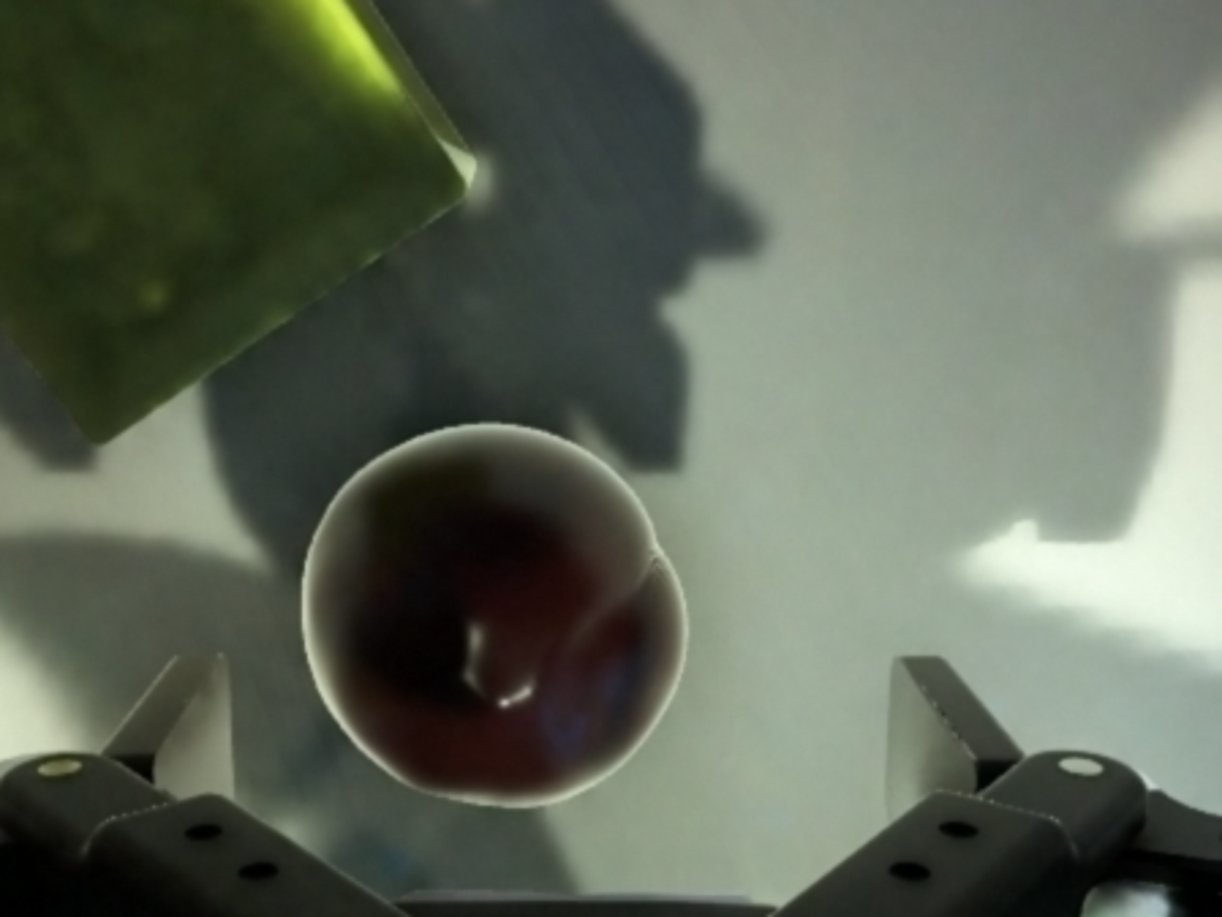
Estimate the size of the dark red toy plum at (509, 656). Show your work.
Actual span: about 5.2 cm
Opposite edges: (403, 443), (578, 794)
Span in pixels = sqrt((578 - 403)^2 + (794 - 443)^2) = 392 px
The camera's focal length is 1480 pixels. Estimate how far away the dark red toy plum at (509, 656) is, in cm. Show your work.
Depth = focal length * actual span / span in pixels = 1480 * 5.2 / 392 = 19.6 cm
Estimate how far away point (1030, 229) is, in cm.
22.2
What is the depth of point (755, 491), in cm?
23.1
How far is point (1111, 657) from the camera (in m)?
0.238
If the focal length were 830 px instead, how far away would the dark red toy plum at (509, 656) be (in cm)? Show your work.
Depth = focal length * actual span / span in pixels = 830 * 5.2 / 392 = 11.0 cm
